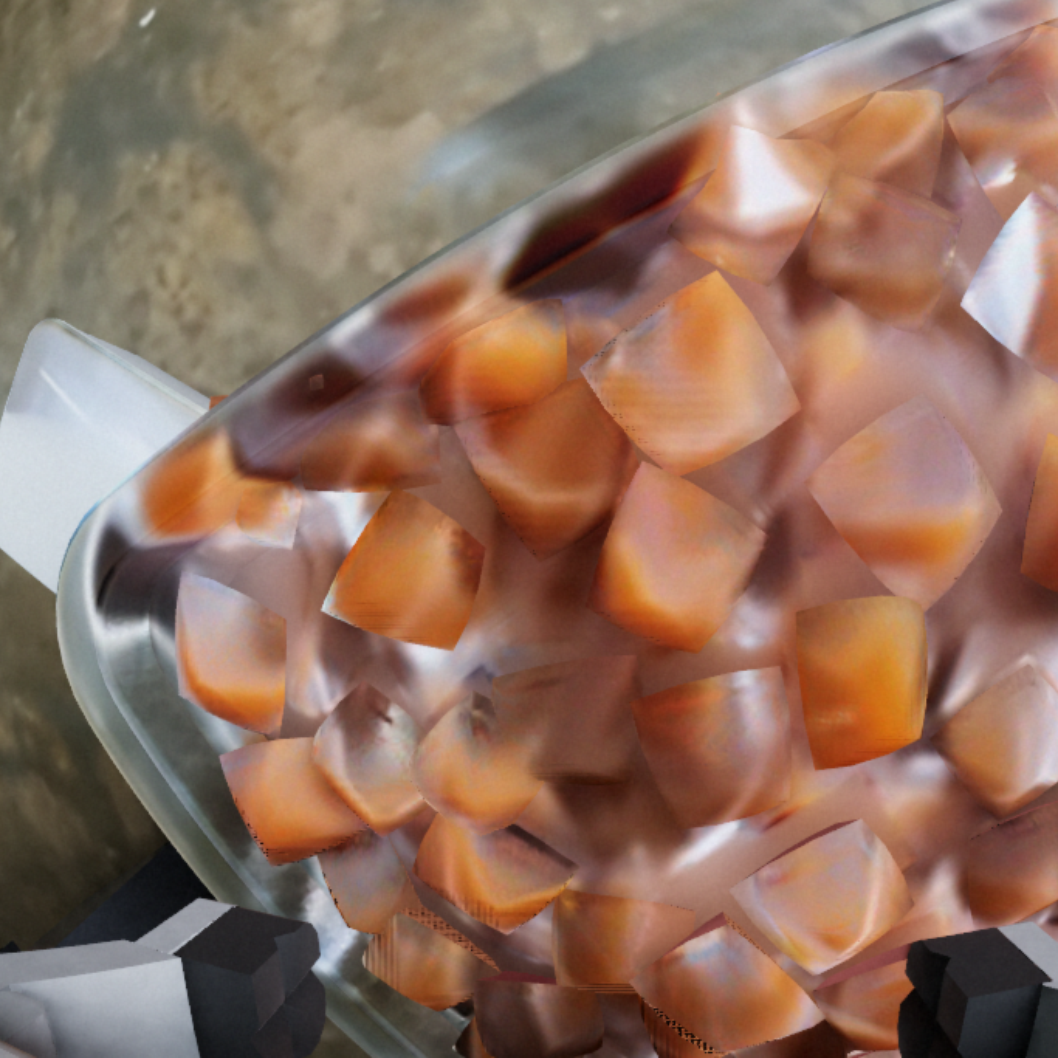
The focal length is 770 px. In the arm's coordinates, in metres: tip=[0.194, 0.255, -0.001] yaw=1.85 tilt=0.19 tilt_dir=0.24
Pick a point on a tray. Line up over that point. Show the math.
Tray: at (609, 228)
Where the gripper would land: (620, 827)
Error right in the image ≈ -0.003 m
Error up in the image ≈ 0.095 m
Image right, in the arm's axes = (cos(yaw), sin(yaw)) = (cos(1.85), sin(1.85)) = (-0.276, 0.961)
Image up, in the arm's axes = (-sin(yaw), cos(yaw)) = (-0.961, -0.276)
Move = error right · image right + error up · image up = -0.003 · (-0.276, 0.961) + 0.095 · (-0.961, -0.276) = (-0.090, -0.029) m
New position = tip + move = (0.194, 0.255) + (-0.090, -0.029) = (0.104, 0.226) m
Length of the move = √((-0.090)² + (-0.029)²) = 0.095 m
Lined up before moving (within 0.02 m)? 0.095 ≥ 0.02, so no
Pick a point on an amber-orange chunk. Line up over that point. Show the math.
Amber-orange chunk: at (843, 643)
Where the gripper would land: (620, 827)
Error right in the image ≈ 0.031 m
Error up in the image ≈ 0.036 m
Image right, in the arm's axes = (cos(yaw), sin(yaw)) = (cos(1.85), sin(1.85)) = (-0.276, 0.961)
Image up, in the arm's axes = (-sin(yaw), cos(yaw)) = (-0.961, -0.276)
Move = error right · image right + error up · image up = 0.031 · (-0.276, 0.961) + 0.036 · (-0.961, -0.276) = (-0.043, 0.020) m
New position = tip + move = (0.194, 0.255) + (-0.043, 0.020) = (0.151, 0.275) m
Length of the move = √((-0.043)² + 0.020²) = 0.047 m
Lined up before moving (within 0.02 m)? 0.047 ≥ 0.02, so no
